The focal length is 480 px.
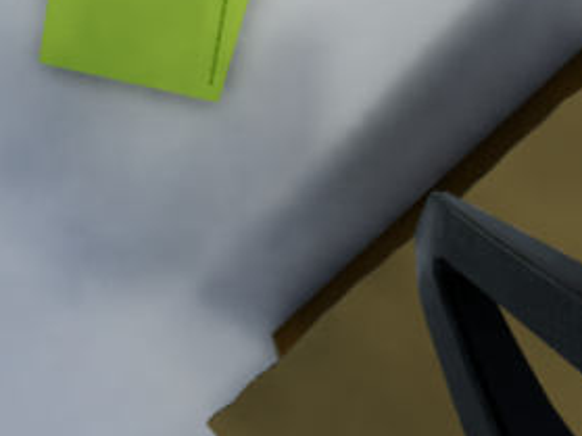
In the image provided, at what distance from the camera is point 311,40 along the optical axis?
20.4cm

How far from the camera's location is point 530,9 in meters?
0.220

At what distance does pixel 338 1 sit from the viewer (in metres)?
0.197

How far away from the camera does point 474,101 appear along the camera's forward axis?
0.782ft

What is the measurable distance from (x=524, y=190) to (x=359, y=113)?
83 mm

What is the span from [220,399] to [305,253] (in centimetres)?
11.2

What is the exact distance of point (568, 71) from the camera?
0.236m

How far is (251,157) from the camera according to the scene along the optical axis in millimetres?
228

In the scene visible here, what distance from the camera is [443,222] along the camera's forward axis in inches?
3.92

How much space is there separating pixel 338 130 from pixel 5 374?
0.229m

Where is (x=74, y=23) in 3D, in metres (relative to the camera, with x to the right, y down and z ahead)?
(-0.085, -0.076, 0.166)

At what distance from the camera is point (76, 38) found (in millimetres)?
169

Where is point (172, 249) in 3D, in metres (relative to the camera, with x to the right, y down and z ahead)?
(-0.063, 0.014, 0.246)

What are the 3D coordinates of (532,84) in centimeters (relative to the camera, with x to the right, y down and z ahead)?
(10.1, -6.3, 24.1)

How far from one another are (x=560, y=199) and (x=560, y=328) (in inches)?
3.78

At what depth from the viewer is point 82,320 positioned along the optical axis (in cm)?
25.8

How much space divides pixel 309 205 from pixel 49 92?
13.5cm
